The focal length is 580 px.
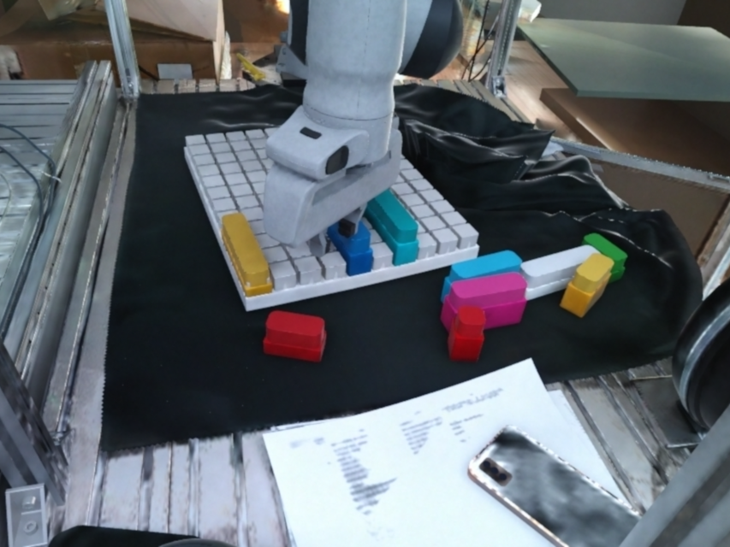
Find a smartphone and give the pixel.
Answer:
(519, 480)

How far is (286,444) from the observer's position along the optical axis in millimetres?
544

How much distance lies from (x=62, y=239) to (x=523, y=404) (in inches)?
21.97

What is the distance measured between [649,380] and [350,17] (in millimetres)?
496

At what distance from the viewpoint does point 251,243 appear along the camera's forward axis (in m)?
0.701

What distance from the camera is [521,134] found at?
3.517ft

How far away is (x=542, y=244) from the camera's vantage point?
2.779ft

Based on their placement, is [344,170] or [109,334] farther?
[109,334]

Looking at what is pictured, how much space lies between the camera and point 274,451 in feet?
1.760

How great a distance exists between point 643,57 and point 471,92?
69.2 cm

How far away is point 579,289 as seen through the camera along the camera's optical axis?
0.712 meters

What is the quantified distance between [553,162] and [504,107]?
29.1 centimetres

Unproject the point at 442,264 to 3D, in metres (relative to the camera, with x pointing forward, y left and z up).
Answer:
(0.777, -0.103, 0.012)

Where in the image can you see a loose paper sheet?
[566, 407]

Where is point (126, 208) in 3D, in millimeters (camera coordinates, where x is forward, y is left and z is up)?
(839, 340, 92)

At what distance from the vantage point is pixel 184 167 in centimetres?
93.8

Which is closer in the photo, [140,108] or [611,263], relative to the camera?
[611,263]

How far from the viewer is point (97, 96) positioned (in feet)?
3.166

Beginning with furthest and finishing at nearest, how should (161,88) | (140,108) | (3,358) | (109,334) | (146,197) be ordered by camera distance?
(161,88)
(140,108)
(146,197)
(109,334)
(3,358)
